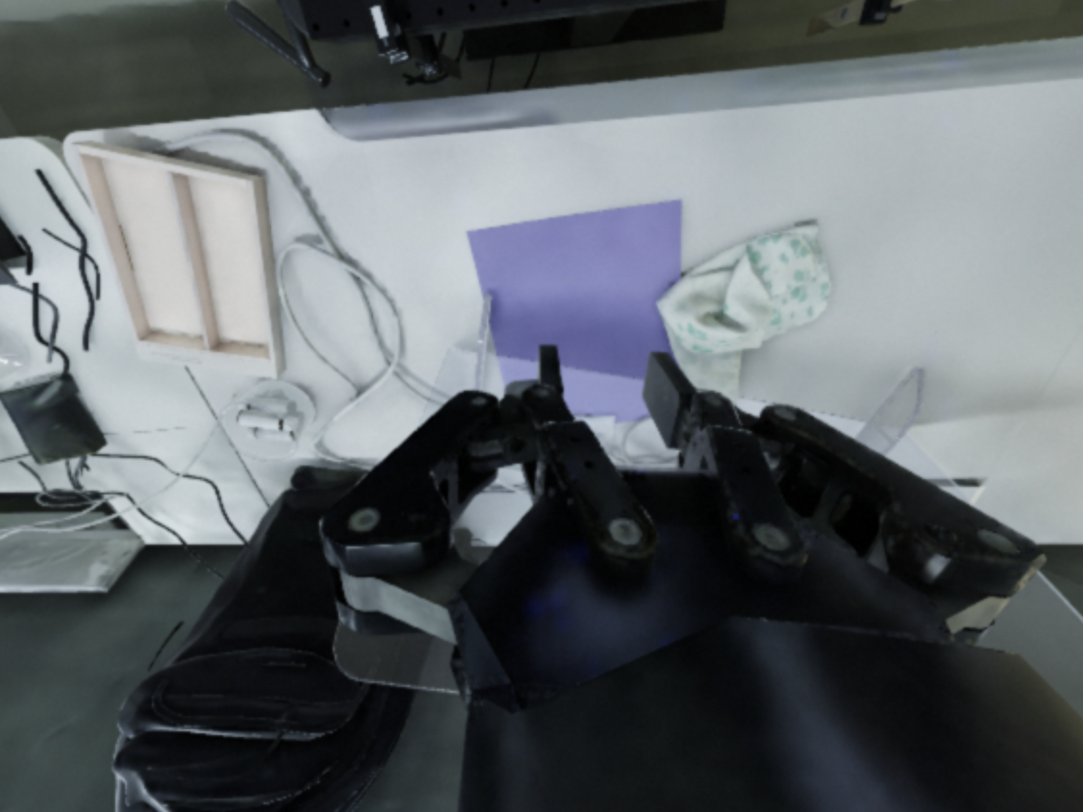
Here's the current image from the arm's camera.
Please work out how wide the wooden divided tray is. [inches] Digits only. 7.8
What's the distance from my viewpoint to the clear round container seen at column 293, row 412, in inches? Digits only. 24.6
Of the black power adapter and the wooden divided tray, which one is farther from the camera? black power adapter
